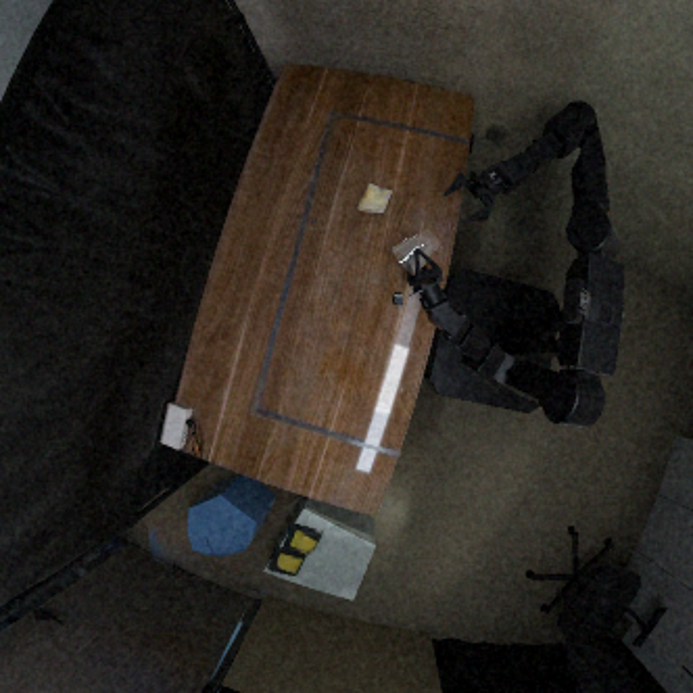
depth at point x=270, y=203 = 114.3 centimeters.
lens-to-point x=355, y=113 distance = 113.8 centimeters.
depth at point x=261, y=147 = 115.0 centimeters.
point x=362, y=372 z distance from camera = 111.7 centimeters.
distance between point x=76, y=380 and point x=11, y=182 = 39.5 centimeters.
